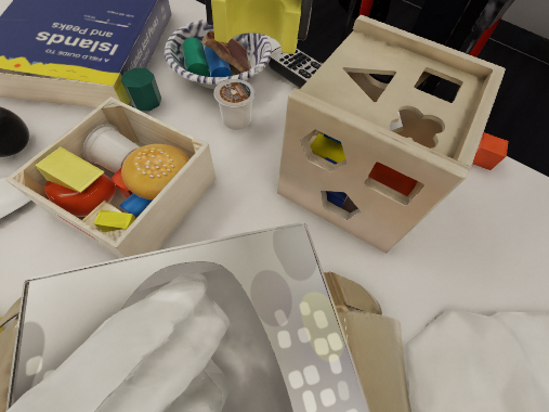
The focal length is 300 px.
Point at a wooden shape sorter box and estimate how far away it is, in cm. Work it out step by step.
Position in the image: (387, 217)
Edge pixels: (343, 229), (415, 34)
Size in pixels = sqrt((415 - 343)**2 + (229 - 34)**2) = 208 px
True size ~ 19.5 cm
Distance from the camera = focal length * true size / size in pixels = 300 * 19.5 / 208 = 28.1 cm
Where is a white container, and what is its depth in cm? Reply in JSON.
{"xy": [94, 151], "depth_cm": 32.0}
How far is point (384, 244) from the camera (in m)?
0.308
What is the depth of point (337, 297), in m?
0.250
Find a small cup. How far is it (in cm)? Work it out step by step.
Position in the image: (232, 106)
Edge pixels: (234, 79), (234, 130)
Size in pixels = 130 - 79 = 51 px
True size ~ 6.2 cm
Distance from the camera = focal length * true size / size in pixels = 300 * 6.2 / 51 = 36.5 cm
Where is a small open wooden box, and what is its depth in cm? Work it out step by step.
Position in the image: (172, 201)
Edge pixels: (67, 131), (182, 219)
Size in pixels = sqrt((182 - 67)**2 + (219 - 131)**2) = 145 px
True size ~ 14.6 cm
Distance from the camera = focal length * true size / size in pixels = 300 * 14.6 / 145 = 30.2 cm
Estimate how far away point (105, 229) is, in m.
0.261
